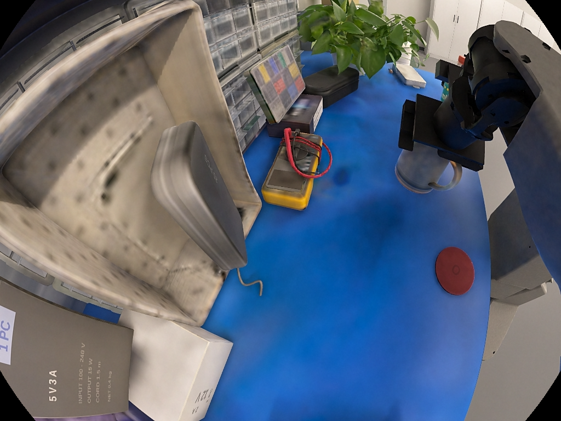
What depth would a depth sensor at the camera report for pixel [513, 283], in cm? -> about 28.6 centimetres
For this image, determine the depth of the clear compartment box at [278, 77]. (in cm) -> about 43.7 centimetres
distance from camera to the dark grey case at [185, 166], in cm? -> about 16.7 centimetres
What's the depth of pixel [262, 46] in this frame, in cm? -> about 41.6 centimetres
